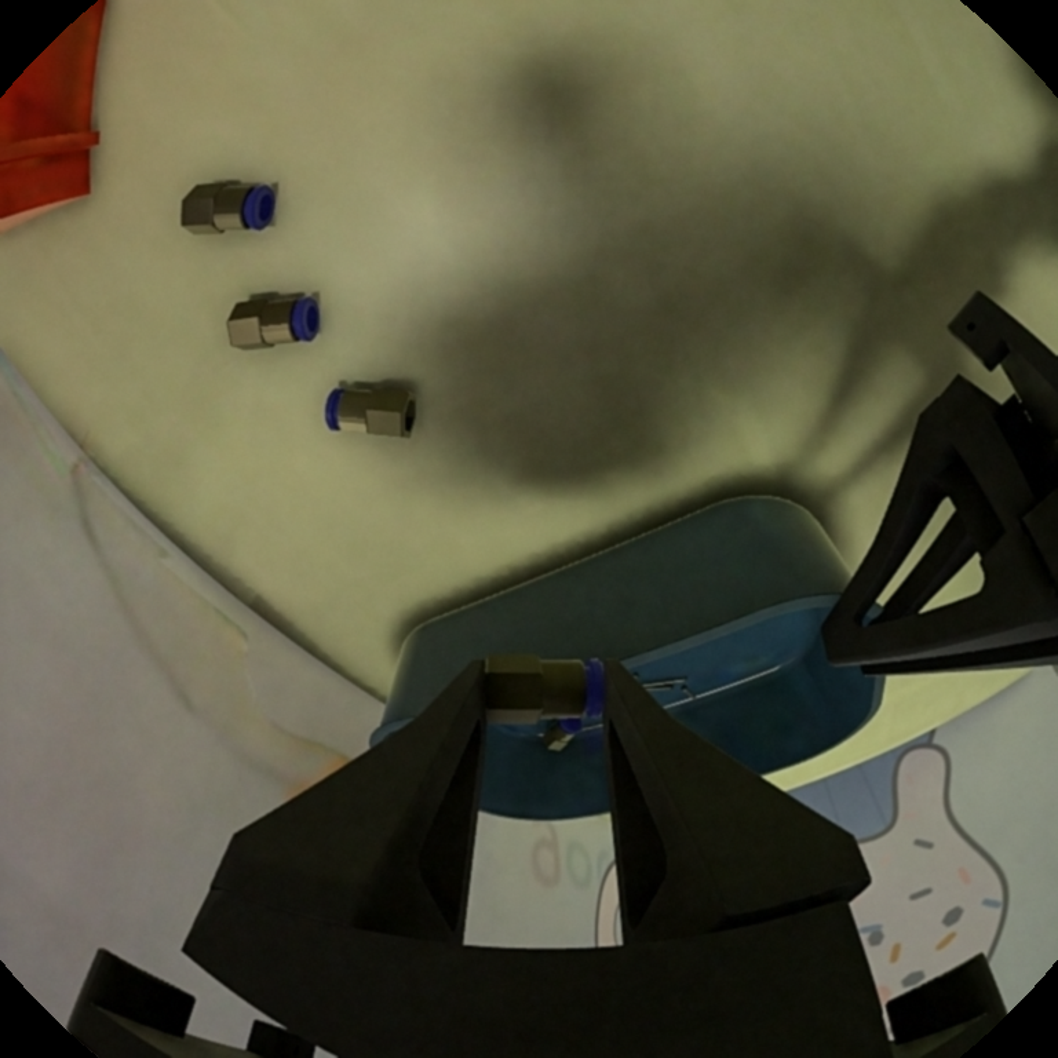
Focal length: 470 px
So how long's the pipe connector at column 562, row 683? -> 28 millimetres
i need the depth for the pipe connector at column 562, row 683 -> 108 millimetres
